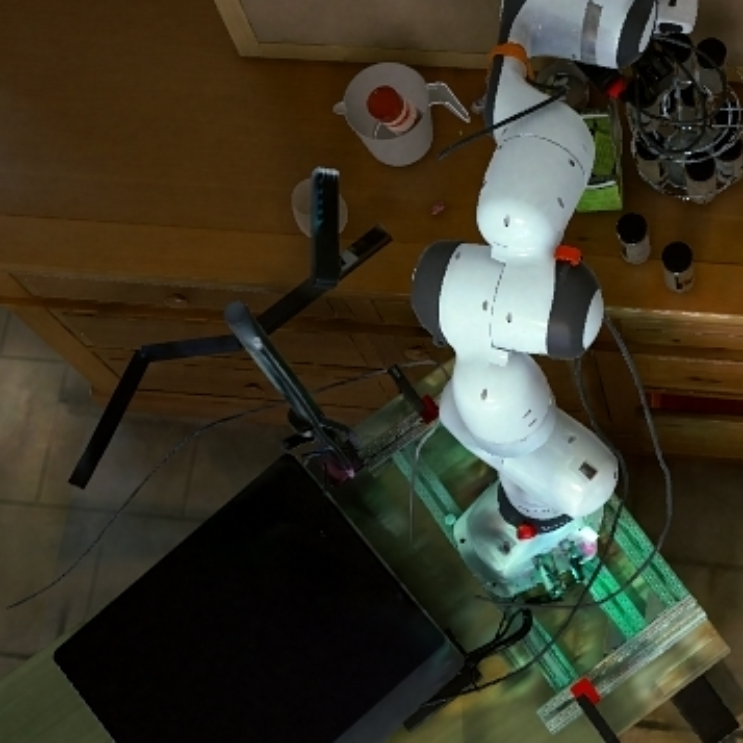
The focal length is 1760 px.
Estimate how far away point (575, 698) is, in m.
2.491
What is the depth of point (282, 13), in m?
2.706
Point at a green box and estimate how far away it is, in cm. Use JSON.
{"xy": [604, 192], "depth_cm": 260.1}
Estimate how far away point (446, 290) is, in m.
1.944
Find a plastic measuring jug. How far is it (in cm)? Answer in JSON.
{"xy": [394, 152], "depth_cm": 266.9}
